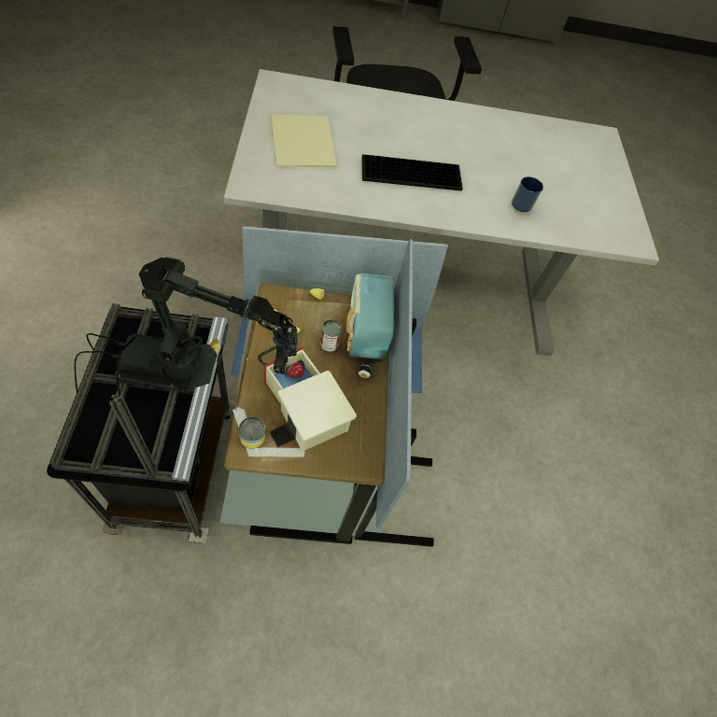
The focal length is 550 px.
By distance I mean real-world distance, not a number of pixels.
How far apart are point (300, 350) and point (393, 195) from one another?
738 millimetres

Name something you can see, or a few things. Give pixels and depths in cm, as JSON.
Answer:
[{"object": "drawer box", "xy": [308, 409], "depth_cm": 136.1}, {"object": "mug", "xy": [529, 196], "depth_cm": 186.5}, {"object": "computer keyboard", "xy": [431, 177], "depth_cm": 193.3}, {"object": "metal can", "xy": [252, 429], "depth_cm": 136.8}]

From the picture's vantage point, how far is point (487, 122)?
219.2 cm

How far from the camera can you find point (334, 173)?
1906mm

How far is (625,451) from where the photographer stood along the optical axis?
2.308m

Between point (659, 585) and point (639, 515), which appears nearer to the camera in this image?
point (659, 585)

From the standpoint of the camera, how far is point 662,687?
6.039ft

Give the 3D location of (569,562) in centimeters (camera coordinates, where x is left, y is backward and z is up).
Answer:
(-78.3, -202.4, -75.5)

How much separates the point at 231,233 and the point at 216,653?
1802 mm

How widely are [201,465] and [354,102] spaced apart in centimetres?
149.0

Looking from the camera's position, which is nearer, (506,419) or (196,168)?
(506,419)

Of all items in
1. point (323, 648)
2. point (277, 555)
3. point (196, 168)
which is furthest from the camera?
point (196, 168)

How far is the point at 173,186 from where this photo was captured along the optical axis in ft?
9.084

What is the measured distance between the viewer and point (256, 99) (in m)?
2.067

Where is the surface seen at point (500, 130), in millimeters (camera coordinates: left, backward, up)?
(-567, -2177, 909)

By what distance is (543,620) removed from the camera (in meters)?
1.903

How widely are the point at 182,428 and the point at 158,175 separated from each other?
1842mm

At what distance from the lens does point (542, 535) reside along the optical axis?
2064 millimetres
